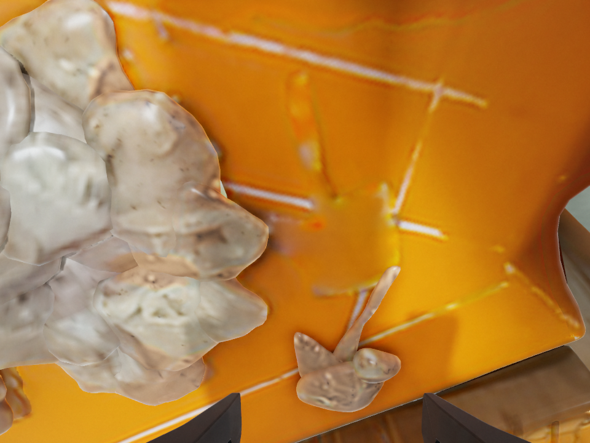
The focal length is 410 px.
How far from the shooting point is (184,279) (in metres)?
0.152

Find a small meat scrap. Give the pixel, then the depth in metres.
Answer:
[330, 384], 0.176 metres

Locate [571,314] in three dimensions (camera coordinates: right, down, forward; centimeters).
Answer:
(11.1, 3.7, 16.0)

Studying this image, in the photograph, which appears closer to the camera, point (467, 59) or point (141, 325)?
point (467, 59)

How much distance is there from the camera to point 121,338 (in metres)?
0.168

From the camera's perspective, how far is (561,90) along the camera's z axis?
118 millimetres

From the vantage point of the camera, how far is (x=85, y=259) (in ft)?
0.507

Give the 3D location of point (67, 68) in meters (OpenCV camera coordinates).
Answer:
(-0.064, -0.043, 0.120)

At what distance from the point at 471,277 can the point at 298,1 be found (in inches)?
4.44

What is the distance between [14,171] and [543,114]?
0.155 meters

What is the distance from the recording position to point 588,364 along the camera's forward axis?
267 millimetres

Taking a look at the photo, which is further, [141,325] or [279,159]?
[141,325]

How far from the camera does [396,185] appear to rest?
0.137 metres

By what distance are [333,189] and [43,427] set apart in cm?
20.1

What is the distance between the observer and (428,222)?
14.3 centimetres

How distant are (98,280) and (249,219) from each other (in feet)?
0.217

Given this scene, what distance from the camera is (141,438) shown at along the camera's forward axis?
0.721 feet
